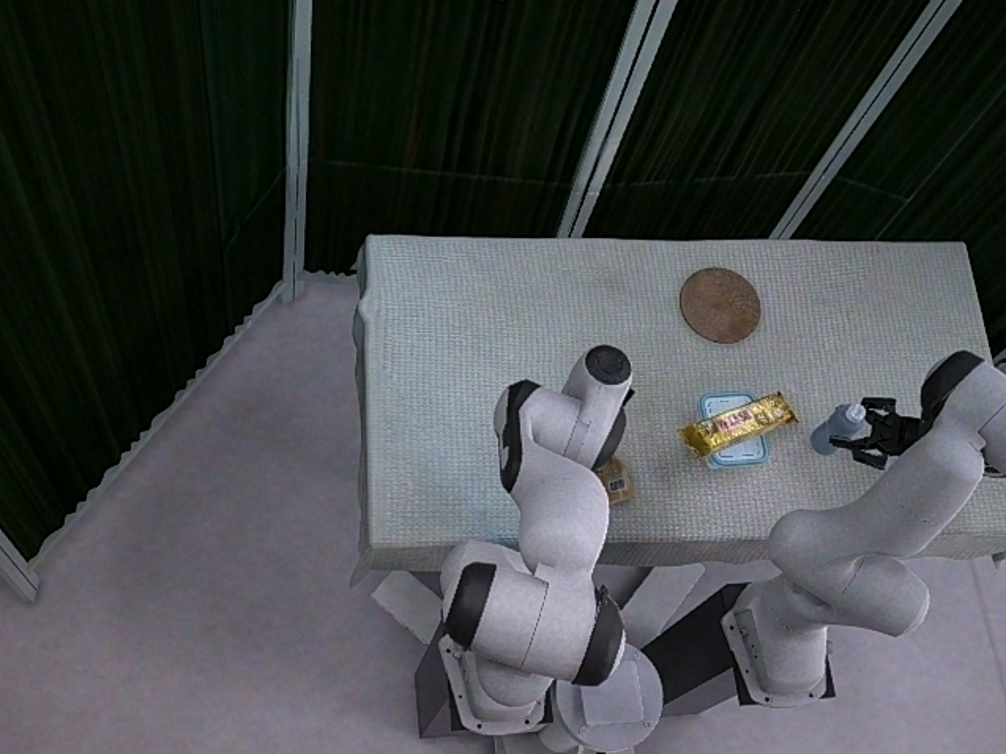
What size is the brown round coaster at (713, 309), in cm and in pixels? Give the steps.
True size: about 16.4 cm
Opposite edges: (682, 286), (758, 324)
Apparent size = sqrt((758 - 682)^2 + (324 - 286)^2) = 85 px
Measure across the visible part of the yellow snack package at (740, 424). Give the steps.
True size: about 20.5 cm
Opposite edges: (686, 445), (788, 406)
Apparent size = sqrt((788 - 686)^2 + (445 - 406)^2) = 109 px
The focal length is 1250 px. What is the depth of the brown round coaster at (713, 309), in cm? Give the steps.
Depth = focal length * true size / apparent size = 1250 * 16.4 / 85 = 241.2 cm
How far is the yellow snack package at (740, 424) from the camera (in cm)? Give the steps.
Depth = focal length * true size / apparent size = 1250 * 20.5 / 109 = 235.1 cm
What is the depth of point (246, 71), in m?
2.12
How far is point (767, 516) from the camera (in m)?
2.28
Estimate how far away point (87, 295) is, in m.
2.12
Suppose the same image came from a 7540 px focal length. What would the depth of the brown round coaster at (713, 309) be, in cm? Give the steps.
Depth = focal length * true size / apparent size = 7540 * 16.4 / 85 = 1454.8 cm
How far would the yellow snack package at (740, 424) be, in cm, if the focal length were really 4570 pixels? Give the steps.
Depth = focal length * true size / apparent size = 4570 * 20.5 / 109 = 859.5 cm
